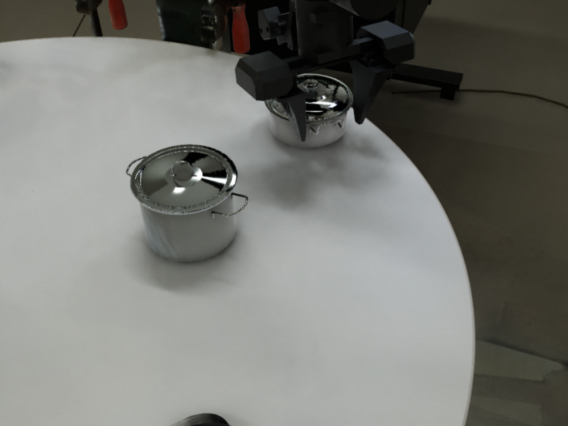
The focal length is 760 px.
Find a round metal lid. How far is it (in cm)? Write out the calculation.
Position in the image: (177, 190)
Endpoints: (130, 179), (237, 179)
Size in the image = 237 - 130 = 107 px
True size ≈ 10.0 cm
Depth = focal length × true size / size in the image = 760 × 10.0 / 107 = 71.0 cm
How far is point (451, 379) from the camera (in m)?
0.621
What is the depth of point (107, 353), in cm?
64.8
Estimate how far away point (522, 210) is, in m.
1.845
